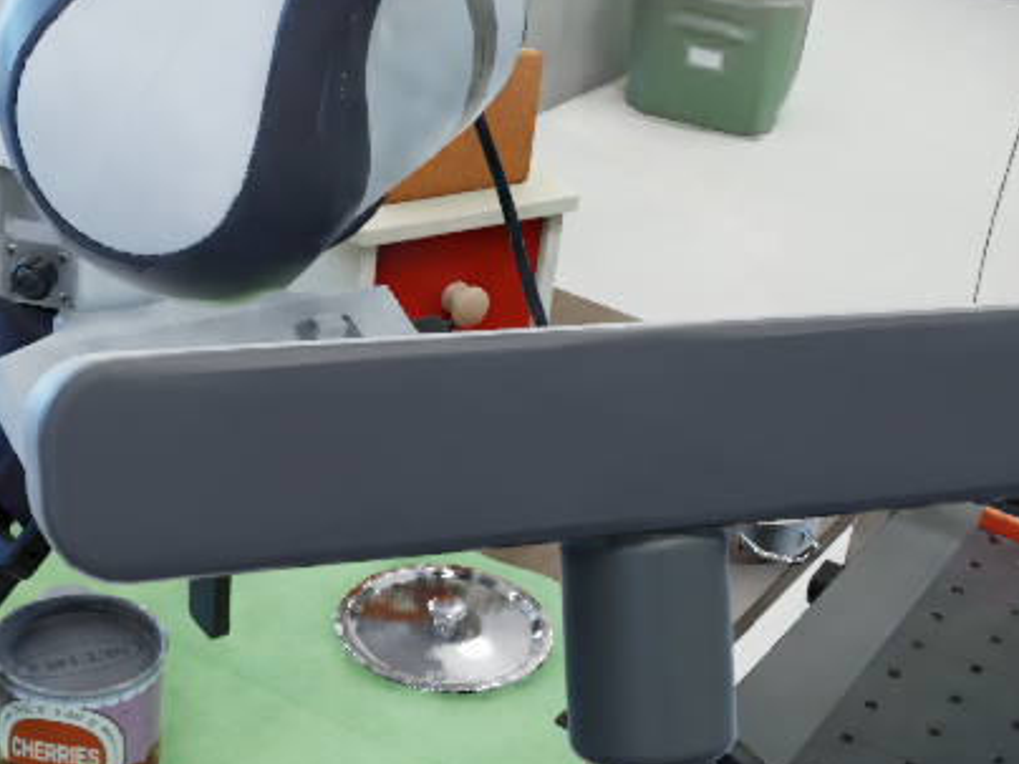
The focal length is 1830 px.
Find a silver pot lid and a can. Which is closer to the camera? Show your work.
Silver pot lid: at (422, 629), depth ≈ 81.9 cm
Can: at (112, 762), depth ≈ 68.7 cm
Compare the depths: 68.7 < 81.9
Answer: can
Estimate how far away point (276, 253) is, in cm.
45.4
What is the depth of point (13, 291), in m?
0.574
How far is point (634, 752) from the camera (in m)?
0.265
